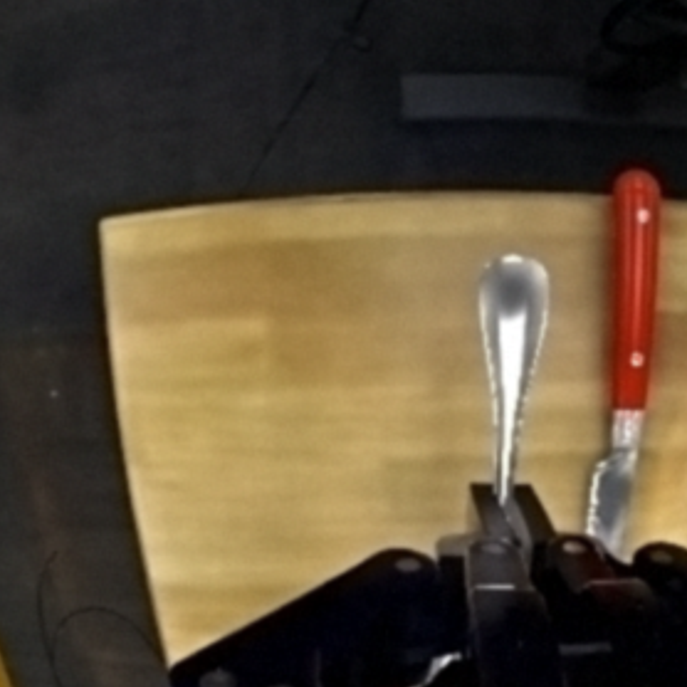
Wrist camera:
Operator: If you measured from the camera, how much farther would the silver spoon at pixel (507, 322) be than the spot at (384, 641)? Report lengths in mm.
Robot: 39 mm.
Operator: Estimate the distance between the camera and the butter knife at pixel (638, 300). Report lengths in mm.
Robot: 195 mm.
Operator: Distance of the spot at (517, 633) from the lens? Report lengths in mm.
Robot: 82 mm.
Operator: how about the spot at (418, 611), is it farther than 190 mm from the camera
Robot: No.
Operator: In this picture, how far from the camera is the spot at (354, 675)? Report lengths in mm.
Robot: 97 mm.
